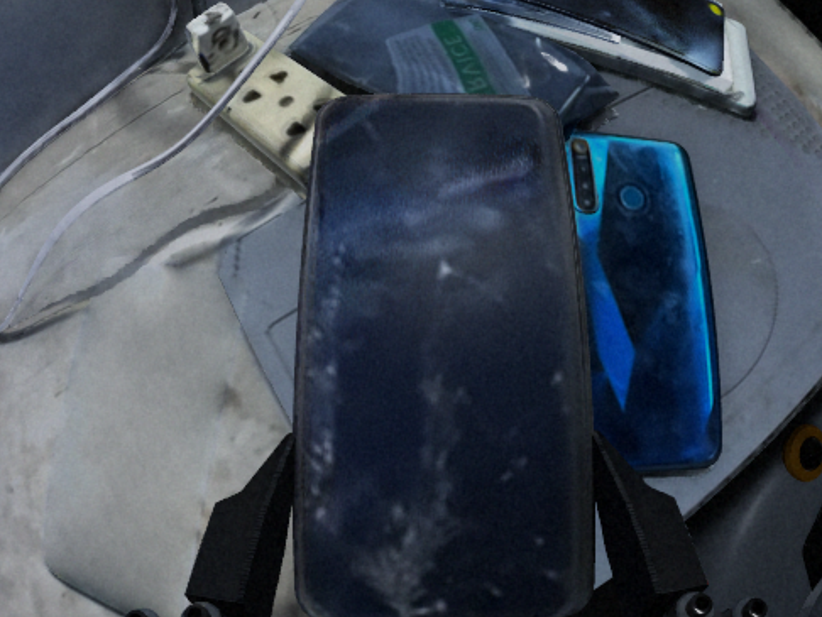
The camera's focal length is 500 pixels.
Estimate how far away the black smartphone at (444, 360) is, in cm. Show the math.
Physical span ≈ 8.6 cm
Edge pixels: (294, 360), (590, 360)
Span in the image = 590 - 294 = 296 px
Distance = focal length × physical span / span in the image = 500 × 8.6 / 296 = 14.5 cm
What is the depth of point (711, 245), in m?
0.219
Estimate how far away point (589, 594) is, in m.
0.120
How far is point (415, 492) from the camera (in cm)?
13.0
